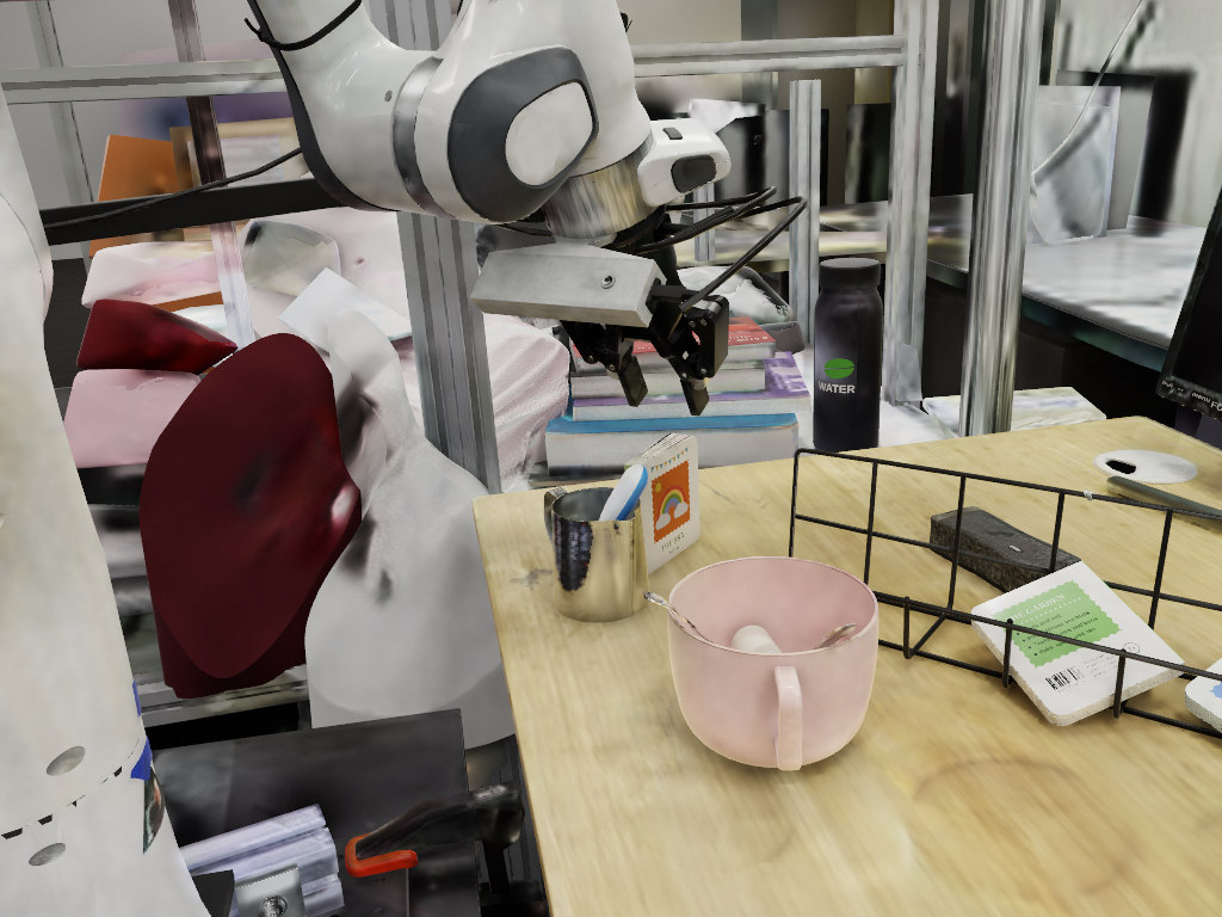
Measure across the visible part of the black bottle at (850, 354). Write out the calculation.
Real size ≈ 7.8 cm
Edge pixels: (814, 354), (881, 355)
Size in pixels = √((881 - 814)² + (355 - 354)²) = 67 px
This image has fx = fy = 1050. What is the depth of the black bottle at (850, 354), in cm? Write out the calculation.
Distance = focal length · real size / size in pixels = 1050 · 7.8 / 67 = 122.2 cm
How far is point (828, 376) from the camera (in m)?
1.234
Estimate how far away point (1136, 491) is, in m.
0.954
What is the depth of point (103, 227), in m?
0.815
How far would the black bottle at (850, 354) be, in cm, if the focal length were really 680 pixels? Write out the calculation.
Distance = focal length · real size / size in pixels = 680 · 7.8 / 67 = 79.2 cm
